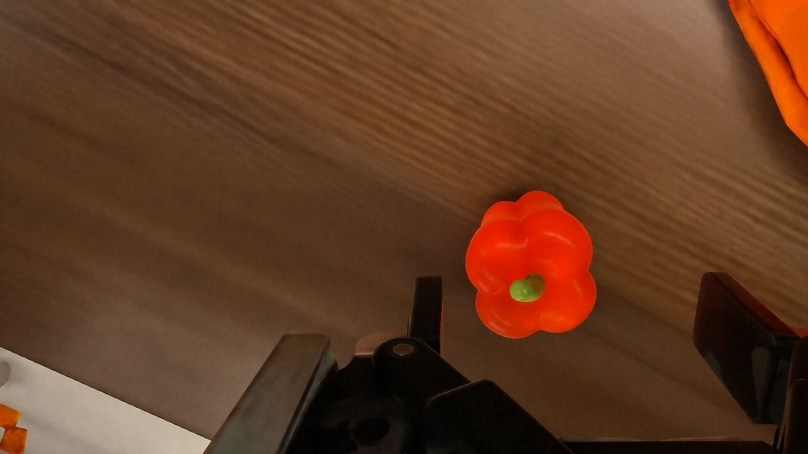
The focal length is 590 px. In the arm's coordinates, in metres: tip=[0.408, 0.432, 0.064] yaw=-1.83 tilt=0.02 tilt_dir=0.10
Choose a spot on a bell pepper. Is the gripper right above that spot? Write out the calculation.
Bell pepper: at (537, 253)
Spot straight below the gripper: (546, 250)
Error right in the image: about -0.004 m
Error up in the image: about -0.001 m
Image right, in the arm's axes = (cos(yaw), sin(yaw)) = (cos(-1.83), sin(-1.83)) = (-0.256, -0.967)
Image up, in the arm's axes = (-sin(yaw), cos(yaw)) = (0.967, -0.256)
Move = error right * image right + error up * image up = -0.004 * (-0.256, -0.967) + (-0.001) * (0.967, -0.256) = (0.000, 0.004) m
New position = tip + move = (0.408, 0.432) + (0.000, 0.004) = (0.408, 0.436) m
Distance to move = sqrt(0.000^2 + 0.004^2) = 0.004 m
Lined up (within 0.02 m)? 0.004 < 0.02, so yes
